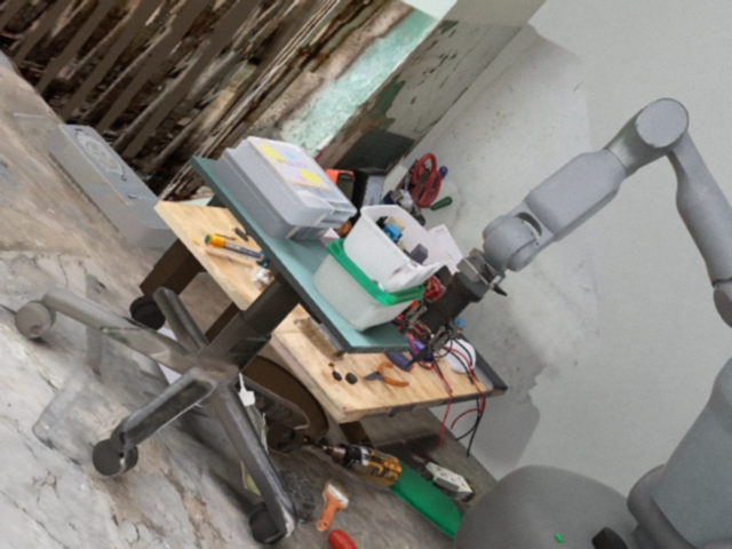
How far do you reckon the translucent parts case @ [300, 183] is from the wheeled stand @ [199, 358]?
Looks like 0.34 m.

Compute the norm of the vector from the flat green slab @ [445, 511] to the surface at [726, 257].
roughly 0.77 m

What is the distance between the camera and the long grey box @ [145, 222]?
Maybe 3.08 m.

